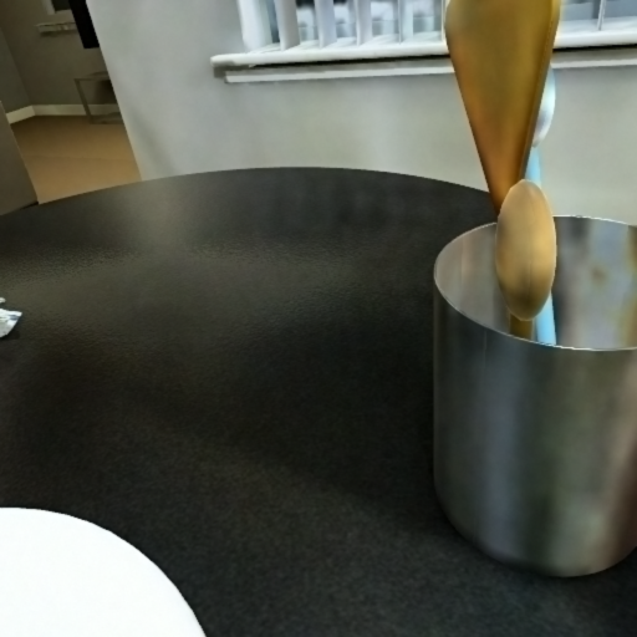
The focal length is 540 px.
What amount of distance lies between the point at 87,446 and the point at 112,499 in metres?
0.06

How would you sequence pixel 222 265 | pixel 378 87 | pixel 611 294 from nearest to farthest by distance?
pixel 611 294, pixel 222 265, pixel 378 87

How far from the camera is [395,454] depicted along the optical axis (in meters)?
0.37

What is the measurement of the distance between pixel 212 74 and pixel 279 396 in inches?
38.60

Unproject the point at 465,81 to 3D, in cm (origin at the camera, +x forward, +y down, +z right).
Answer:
(28.7, -12.6, 7.8)

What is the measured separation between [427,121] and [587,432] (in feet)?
3.02

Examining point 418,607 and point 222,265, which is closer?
point 418,607

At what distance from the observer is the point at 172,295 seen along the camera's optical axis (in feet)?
1.93

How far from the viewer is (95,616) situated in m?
0.08

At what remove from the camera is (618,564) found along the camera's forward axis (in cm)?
28.9

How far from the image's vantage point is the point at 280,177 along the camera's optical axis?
86.2 centimetres

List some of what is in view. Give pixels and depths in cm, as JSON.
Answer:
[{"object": "wooden spoon", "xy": [533, 280], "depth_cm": 18.8}]

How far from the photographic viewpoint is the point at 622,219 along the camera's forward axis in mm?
979

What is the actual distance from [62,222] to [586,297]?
74.6 cm

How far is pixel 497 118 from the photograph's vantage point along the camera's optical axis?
0.27m

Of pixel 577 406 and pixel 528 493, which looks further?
pixel 528 493

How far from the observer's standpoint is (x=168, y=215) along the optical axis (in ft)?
2.57

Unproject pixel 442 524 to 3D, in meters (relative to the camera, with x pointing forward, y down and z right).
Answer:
(0.321, 0.122, 0.074)
